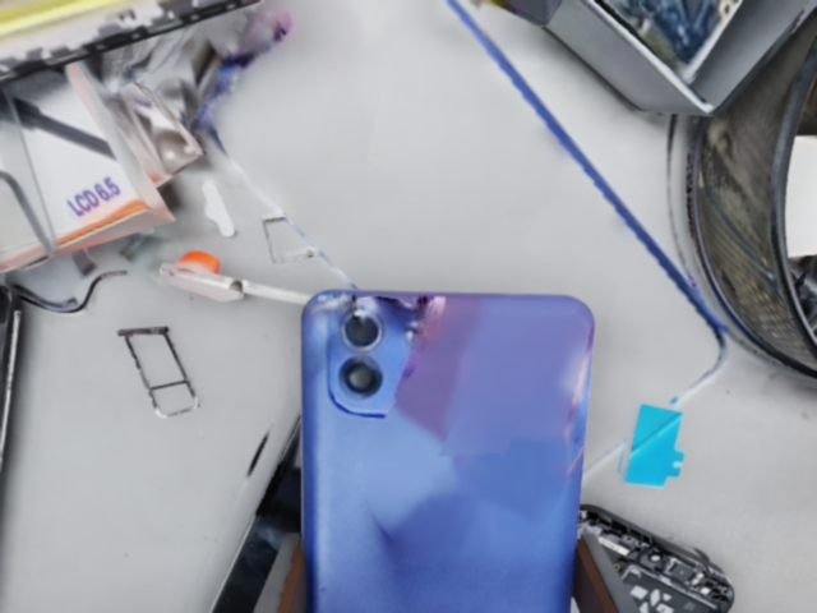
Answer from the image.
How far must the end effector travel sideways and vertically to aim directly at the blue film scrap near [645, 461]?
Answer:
7.3 cm to the right and 1.0 cm up to line up with the blue film scrap near [645, 461].
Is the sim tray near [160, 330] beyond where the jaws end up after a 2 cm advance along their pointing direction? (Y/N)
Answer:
Y.
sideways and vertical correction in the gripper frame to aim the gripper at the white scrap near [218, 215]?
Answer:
The in-plane displacement from the gripper axis to the white scrap near [218, 215] amounts to 6.6 cm to the left and 9.5 cm up.
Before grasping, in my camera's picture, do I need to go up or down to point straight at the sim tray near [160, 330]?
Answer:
In the picture, up.
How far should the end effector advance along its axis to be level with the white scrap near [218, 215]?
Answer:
I'd say 3.2 cm.
